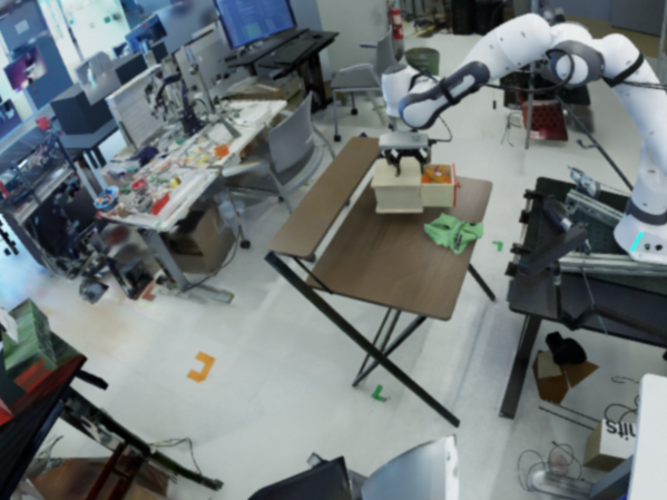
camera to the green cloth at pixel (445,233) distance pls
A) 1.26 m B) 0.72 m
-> A) 1.26 m
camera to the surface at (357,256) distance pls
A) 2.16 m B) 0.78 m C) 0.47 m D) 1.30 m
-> D) 1.30 m
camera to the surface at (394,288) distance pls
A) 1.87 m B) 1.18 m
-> B) 1.18 m
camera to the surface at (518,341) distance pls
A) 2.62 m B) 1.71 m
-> B) 1.71 m
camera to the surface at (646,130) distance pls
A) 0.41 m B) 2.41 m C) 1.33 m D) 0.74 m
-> D) 0.74 m
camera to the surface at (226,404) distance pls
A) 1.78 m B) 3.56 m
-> A) 1.78 m
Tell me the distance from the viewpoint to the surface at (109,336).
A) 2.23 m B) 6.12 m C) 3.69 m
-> A) 2.23 m
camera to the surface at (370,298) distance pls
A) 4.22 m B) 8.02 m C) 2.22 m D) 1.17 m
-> D) 1.17 m
